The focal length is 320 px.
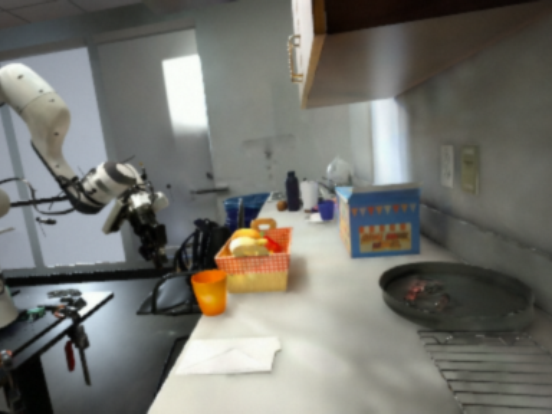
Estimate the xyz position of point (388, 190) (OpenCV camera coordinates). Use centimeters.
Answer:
(30.5, -4.5, 90.1)

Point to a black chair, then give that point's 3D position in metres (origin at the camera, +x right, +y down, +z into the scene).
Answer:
(161, 302), at (-0.627, 0.522, 1.702)

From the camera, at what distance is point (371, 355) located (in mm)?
510

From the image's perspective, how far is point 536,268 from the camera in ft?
1.973

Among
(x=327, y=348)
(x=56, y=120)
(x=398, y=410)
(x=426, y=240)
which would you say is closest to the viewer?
(x=398, y=410)

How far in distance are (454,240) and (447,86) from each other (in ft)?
1.344

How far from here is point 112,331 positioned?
235.9cm

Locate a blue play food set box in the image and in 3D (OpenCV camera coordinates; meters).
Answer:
[361,233], at (0.241, 0.076, 0.935)

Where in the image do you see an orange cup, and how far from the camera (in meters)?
(212,302), 0.658 meters

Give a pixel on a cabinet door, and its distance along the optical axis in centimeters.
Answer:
(315,28), 49.3 centimeters

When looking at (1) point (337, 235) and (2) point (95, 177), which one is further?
(1) point (337, 235)

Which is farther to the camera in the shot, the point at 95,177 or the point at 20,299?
the point at 20,299

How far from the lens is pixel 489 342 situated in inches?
20.60

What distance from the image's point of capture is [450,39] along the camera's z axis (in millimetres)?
614

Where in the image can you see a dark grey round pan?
(475, 286)

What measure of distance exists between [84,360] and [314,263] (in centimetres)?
74.8

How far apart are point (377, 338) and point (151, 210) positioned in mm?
694

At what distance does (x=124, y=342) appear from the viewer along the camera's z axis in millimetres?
2190

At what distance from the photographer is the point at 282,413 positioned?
0.409 m

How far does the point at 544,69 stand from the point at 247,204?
6.936 ft

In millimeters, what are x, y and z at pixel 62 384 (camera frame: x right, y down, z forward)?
(-1261, 1048, 1797)

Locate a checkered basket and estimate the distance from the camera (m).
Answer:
(243, 268), 0.747 m

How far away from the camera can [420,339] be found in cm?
54.2
